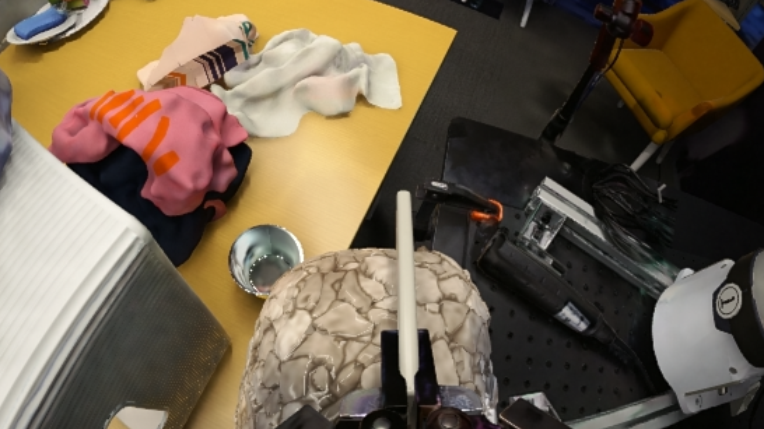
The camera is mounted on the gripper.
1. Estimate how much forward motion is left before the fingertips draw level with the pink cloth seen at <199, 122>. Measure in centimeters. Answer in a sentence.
In the gripper's forward direction, the gap from the tips to the pink cloth seen at <199, 122> measures 27.9 cm.
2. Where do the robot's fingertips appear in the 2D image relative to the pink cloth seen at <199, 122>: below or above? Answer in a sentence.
The robot's fingertips appear below the pink cloth seen at <199, 122> in the 2D image.
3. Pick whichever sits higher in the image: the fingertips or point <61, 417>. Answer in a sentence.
In the image, the fingertips appear higher than point <61, 417>.
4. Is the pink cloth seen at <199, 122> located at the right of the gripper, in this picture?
no
